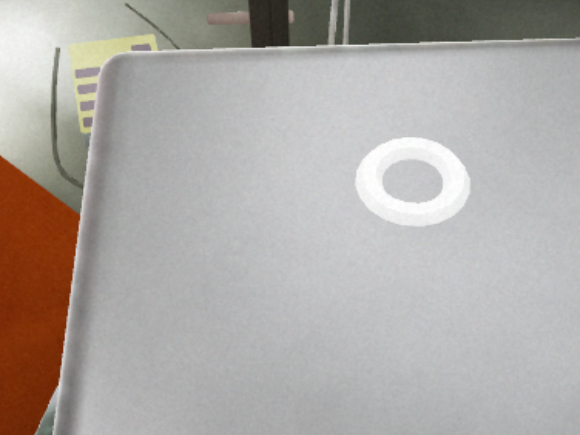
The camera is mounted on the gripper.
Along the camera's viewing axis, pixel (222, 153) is 118 millimeters out.
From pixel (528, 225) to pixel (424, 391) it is 24 millimeters.
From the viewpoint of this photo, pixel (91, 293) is 107 millimeters away.
